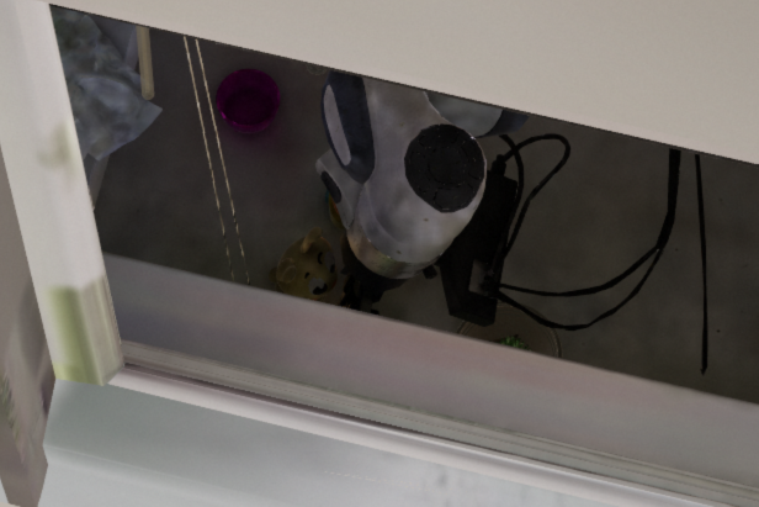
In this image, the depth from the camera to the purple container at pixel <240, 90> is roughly 3.4 m.
